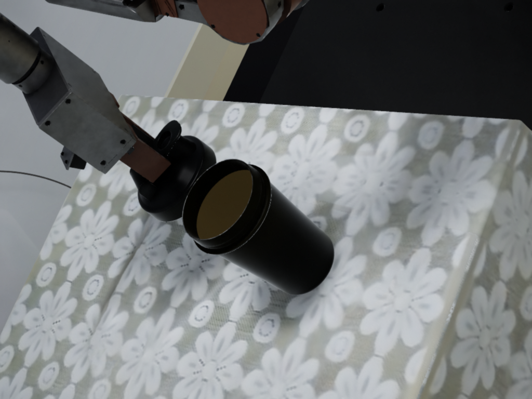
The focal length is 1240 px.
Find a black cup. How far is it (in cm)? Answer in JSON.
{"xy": [292, 242], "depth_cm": 110.0}
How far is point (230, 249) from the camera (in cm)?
106.9
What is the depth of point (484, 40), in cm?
141.0
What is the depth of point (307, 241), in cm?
111.6
